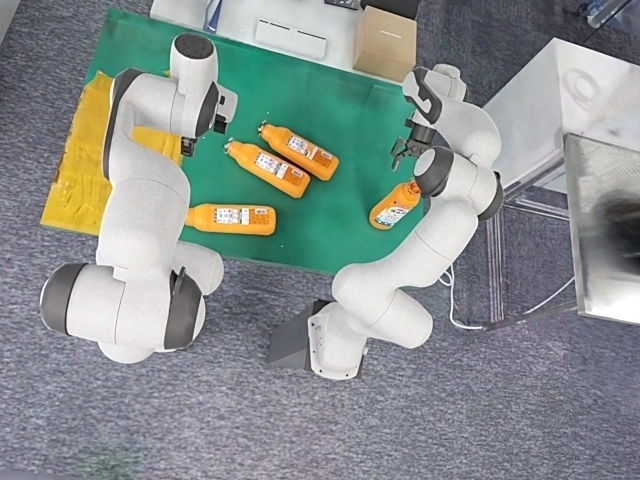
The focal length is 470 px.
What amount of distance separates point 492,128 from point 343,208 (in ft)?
2.193

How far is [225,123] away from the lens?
3.297 ft

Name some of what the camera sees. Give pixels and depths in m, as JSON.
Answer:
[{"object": "orange bottle", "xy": [259, 219], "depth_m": 1.450}, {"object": "flat white box", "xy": [285, 37], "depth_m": 1.767}, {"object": "brown cardboard box", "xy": [394, 33], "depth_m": 1.800}, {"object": "upright rectangular panel", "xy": [213, 6], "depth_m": 1.644}]

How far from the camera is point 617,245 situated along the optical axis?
1.878 m

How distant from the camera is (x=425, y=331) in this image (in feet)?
3.504

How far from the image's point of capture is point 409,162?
1756 mm

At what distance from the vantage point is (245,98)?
1653mm

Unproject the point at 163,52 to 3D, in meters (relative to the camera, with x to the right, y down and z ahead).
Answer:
(-0.536, -0.642, 1.622)

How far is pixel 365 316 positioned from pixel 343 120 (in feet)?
2.967

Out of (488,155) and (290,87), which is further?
(290,87)

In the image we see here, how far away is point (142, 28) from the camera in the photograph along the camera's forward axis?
162.8 centimetres

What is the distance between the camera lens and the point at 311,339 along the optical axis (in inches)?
53.88

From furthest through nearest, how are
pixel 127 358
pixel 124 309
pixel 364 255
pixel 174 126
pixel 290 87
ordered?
1. pixel 290 87
2. pixel 364 255
3. pixel 174 126
4. pixel 127 358
5. pixel 124 309

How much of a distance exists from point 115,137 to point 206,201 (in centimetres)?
76.1

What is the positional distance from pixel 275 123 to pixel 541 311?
1363 mm

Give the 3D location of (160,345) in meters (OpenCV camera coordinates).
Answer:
(-0.225, 0.148, 0.667)

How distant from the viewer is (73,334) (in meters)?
0.648

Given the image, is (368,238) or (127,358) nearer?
(127,358)
